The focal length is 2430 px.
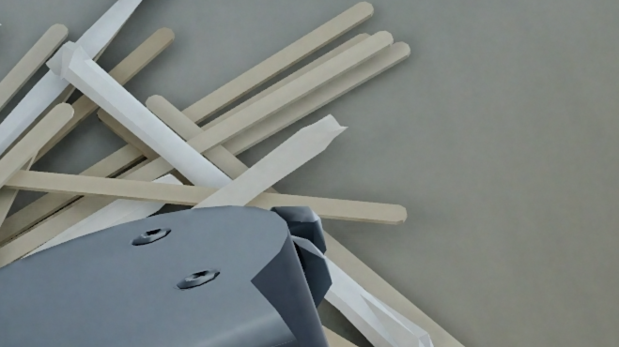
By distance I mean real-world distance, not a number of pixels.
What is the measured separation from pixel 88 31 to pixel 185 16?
2.9 centimetres

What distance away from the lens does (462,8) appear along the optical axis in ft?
2.344

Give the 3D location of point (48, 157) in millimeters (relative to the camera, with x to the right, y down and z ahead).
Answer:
(-74, -5, 692)

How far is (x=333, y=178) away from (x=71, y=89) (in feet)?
0.273

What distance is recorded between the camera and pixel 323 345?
305 millimetres

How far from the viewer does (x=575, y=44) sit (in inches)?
27.68

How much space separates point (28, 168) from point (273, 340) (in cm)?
41.4

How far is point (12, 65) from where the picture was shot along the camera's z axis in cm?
71.3

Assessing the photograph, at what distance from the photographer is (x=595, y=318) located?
64.5 cm

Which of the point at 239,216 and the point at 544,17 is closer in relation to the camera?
the point at 239,216

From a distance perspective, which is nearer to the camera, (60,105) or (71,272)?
(71,272)

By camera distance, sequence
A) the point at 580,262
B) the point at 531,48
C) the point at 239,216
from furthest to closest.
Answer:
the point at 531,48
the point at 580,262
the point at 239,216

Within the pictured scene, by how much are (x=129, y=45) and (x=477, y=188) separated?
115mm

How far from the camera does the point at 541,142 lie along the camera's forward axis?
68.2 centimetres

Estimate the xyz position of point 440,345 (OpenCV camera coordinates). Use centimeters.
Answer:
(3.4, 4.6, 64.0)

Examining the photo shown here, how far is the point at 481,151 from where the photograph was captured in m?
0.682

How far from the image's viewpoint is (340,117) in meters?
0.693

